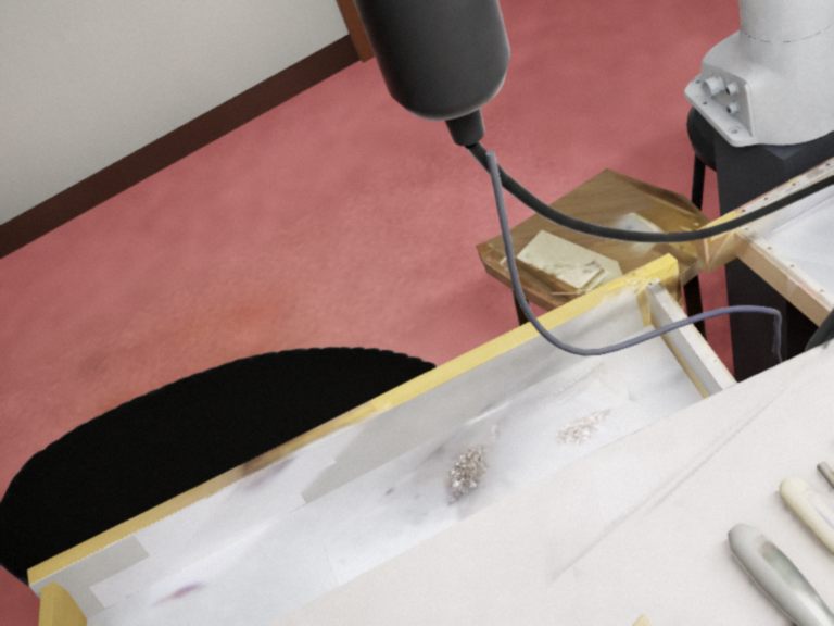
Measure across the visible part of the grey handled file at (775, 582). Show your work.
Real size ≈ 2.8 cm
Endpoints: (765, 593), (794, 564)
Apparent size = sqrt((794 - 765)^2 + (593 - 564)^2) = 41 px
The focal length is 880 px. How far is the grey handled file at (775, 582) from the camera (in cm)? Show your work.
Distance from the camera = focal length * real size / apparent size = 880 * 2.8 / 41 = 60.1 cm
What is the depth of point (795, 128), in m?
1.114
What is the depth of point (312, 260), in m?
2.439
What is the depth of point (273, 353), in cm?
164.0
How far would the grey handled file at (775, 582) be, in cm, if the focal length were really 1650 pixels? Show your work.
Distance from the camera = focal length * real size / apparent size = 1650 * 2.8 / 41 = 112.7 cm
